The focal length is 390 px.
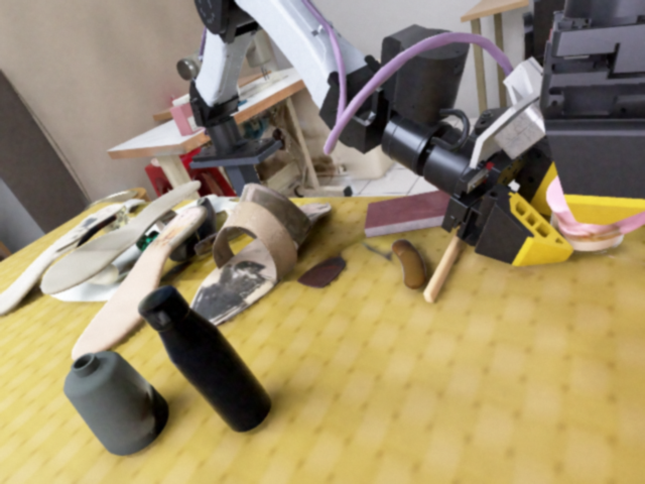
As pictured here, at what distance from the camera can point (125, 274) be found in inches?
20.91

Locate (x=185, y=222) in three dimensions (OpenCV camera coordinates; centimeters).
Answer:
(-17.9, -2.6, 51.5)

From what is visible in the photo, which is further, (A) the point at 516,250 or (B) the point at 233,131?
(B) the point at 233,131

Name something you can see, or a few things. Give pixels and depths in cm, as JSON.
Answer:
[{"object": "dark grey cylinder", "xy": [113, 396], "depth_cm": 26.5}, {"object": "beige sandal", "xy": [233, 291], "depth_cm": 40.7}, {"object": "black bottle", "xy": [217, 361], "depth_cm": 23.9}, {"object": "brown handle", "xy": [413, 273], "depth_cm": 33.6}, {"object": "dark red block", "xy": [400, 218], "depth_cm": 41.7}, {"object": "beige shoe sole", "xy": [116, 216], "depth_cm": 61.2}]

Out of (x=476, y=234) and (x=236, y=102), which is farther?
(x=236, y=102)

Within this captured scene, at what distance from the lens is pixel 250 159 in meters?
0.760

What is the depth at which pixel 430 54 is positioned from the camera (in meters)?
0.316

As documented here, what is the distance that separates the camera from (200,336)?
233 millimetres

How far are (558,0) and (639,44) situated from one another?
308 mm

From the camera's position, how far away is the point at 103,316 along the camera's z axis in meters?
0.438

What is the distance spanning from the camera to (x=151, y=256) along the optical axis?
47.4 centimetres

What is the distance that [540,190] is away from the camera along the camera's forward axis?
0.358 meters

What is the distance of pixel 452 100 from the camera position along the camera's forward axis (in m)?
0.347

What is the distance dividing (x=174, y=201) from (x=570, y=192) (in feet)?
1.710

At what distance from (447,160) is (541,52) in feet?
0.639

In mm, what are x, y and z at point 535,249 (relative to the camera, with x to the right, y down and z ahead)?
(165, 6, 303)

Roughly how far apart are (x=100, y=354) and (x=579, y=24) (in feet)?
1.121

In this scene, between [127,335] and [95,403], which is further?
[127,335]
